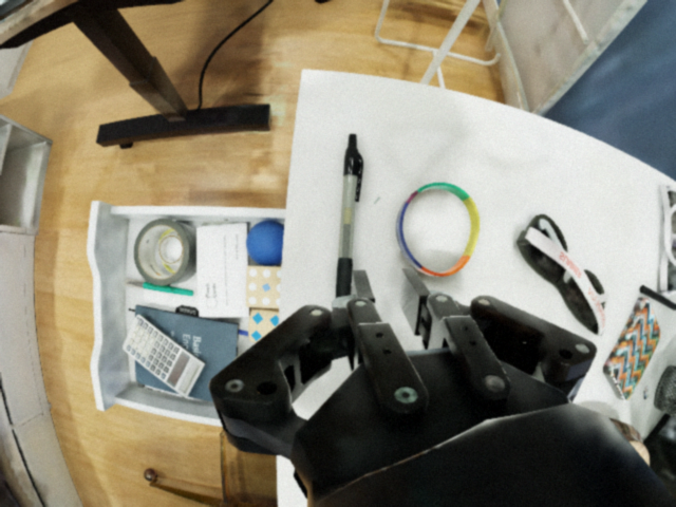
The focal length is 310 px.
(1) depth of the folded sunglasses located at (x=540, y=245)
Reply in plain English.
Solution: It's about 19.9 centimeters away.
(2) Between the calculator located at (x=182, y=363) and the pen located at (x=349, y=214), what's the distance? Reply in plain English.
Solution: ~36.4 centimeters
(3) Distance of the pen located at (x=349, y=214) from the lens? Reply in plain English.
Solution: Close to 20.4 centimeters.
